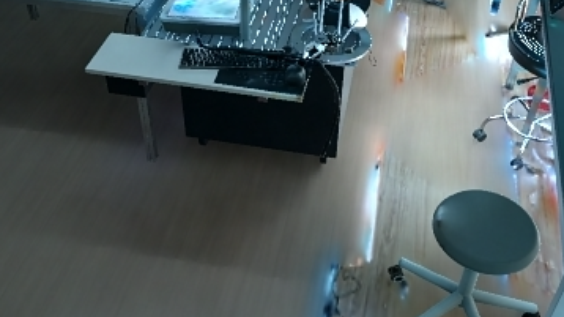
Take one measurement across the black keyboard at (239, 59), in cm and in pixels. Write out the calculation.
Physical size ~ 35.7 cm
Opposite edges: (181, 58), (284, 60)
Apparent size = sqrt((284 - 181)**2 + (60 - 58)**2) = 103 px
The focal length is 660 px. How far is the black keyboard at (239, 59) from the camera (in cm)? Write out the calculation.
Depth = focal length * physical size / apparent size = 660 * 35.7 / 103 = 228.8 cm
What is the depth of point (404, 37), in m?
3.767
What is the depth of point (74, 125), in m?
3.158
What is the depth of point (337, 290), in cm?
245.9
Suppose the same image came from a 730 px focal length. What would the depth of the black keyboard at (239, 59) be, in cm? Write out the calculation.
Depth = focal length * physical size / apparent size = 730 * 35.7 / 103 = 253.0 cm
